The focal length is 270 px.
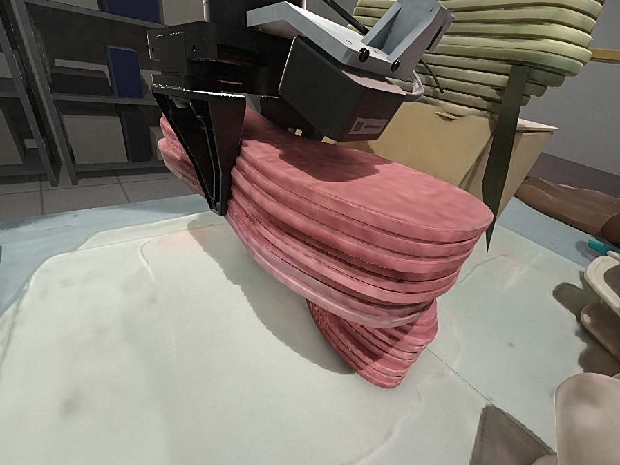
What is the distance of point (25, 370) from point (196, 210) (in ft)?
0.762

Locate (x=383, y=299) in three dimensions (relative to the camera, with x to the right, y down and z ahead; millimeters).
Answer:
(33, 31, 125)

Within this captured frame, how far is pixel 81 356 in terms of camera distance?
18.3 centimetres

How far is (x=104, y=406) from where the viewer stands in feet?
0.532

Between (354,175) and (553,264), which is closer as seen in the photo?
(354,175)

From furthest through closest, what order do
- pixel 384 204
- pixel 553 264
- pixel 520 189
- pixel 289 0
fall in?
pixel 520 189
pixel 553 264
pixel 289 0
pixel 384 204

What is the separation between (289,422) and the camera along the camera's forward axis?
0.175m

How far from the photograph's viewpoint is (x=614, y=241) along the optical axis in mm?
512

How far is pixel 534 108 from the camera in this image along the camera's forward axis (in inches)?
58.45

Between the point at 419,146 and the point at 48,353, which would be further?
the point at 419,146

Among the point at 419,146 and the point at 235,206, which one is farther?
the point at 419,146

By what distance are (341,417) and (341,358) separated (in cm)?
4.4

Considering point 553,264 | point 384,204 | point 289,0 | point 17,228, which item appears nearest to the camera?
point 384,204

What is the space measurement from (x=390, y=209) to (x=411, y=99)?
9.4cm

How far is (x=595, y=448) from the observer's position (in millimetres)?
106

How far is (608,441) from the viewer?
0.345 ft

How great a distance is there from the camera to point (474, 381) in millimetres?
226

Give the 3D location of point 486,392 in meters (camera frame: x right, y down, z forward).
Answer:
(0.140, 0.128, 0.220)

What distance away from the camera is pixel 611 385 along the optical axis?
127 millimetres

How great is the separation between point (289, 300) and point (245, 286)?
0.152 feet

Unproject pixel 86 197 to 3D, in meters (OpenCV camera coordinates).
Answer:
(-1.367, -0.215, 1.642)

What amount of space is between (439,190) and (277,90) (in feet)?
0.333

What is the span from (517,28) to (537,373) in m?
0.293
